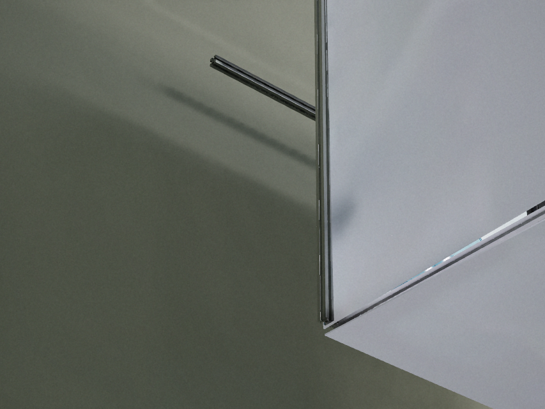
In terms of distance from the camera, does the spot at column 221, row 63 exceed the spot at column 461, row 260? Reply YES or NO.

YES

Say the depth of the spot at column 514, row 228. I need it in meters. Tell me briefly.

Looks like 2.98 meters.

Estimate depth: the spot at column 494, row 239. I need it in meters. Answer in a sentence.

The depth is 3.01 meters.

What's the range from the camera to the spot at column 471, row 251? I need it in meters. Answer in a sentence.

It's 3.05 meters away.

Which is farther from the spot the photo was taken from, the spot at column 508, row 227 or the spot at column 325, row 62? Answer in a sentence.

The spot at column 325, row 62 is the farther one.

